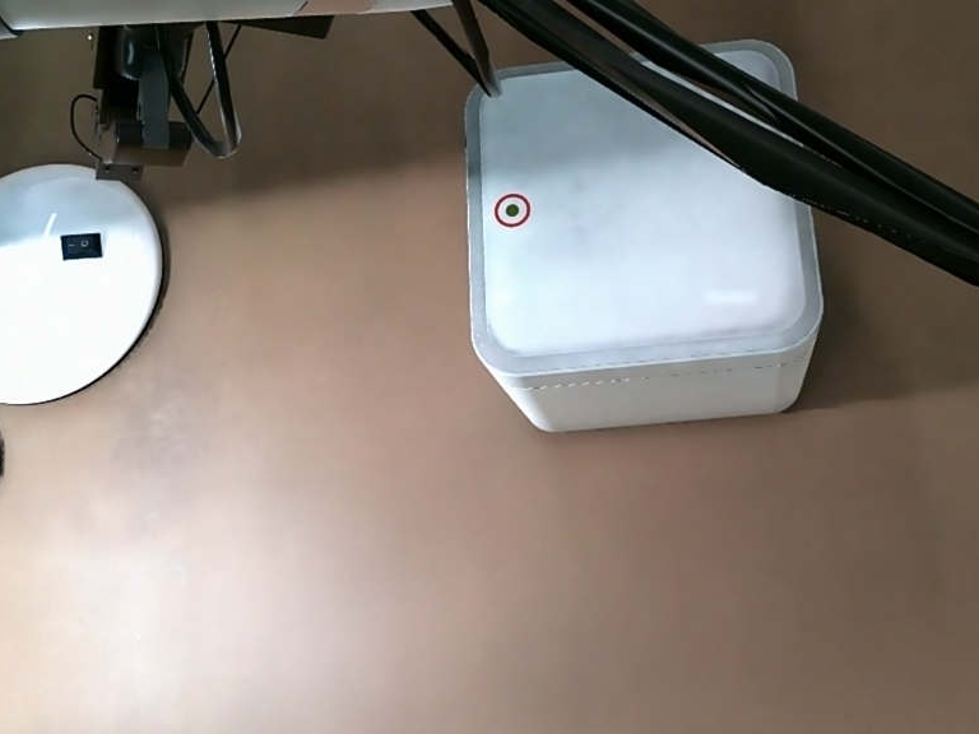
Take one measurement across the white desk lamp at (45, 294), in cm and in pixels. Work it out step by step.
Actual size ≈ 13.7 cm
Edges: (45, 165), (45, 402)
Size in the image = 402 - 165 = 237 px
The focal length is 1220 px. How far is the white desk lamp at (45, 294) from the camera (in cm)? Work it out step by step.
Distance = focal length * actual size / size in the image = 1220 * 13.7 / 237 = 70.5 cm
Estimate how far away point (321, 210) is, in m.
0.680
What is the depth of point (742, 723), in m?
0.570
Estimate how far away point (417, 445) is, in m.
0.631
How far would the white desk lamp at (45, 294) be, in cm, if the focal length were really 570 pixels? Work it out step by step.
Distance = focal length * actual size / size in the image = 570 * 13.7 / 237 = 32.9 cm
